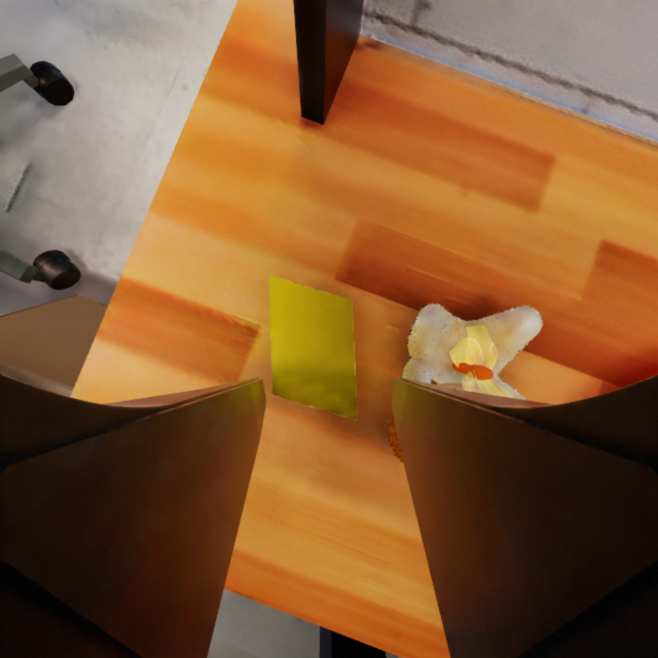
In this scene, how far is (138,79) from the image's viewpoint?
0.784 m

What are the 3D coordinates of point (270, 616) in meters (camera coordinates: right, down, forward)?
(-0.109, 0.541, 0.687)

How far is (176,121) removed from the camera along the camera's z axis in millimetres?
776

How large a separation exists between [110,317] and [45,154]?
0.868 metres

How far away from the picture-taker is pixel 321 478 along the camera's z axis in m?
0.153

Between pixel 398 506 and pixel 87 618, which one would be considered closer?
pixel 87 618

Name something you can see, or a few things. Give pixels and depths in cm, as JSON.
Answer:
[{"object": "yellow block", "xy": [327, 324], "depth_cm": 11.8}]

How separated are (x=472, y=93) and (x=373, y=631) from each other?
0.780 feet

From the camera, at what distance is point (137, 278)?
0.522ft

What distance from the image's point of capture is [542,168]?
16.5 centimetres

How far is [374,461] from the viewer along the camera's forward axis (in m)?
0.154

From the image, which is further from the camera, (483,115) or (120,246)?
(120,246)

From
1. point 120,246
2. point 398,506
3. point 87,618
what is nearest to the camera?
point 87,618

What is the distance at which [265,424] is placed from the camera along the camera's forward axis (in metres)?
0.155

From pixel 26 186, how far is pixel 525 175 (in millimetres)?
961

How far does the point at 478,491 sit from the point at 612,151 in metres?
0.186

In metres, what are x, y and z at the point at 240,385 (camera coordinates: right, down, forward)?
(-0.022, 0.014, 0.091)

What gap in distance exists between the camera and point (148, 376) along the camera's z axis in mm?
156
